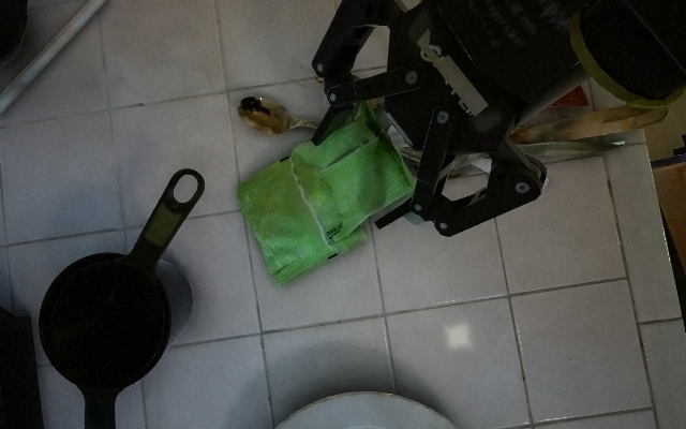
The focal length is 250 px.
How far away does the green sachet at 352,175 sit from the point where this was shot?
about 203mm
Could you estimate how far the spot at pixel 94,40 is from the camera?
about 239mm
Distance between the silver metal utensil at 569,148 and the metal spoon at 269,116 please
about 264mm
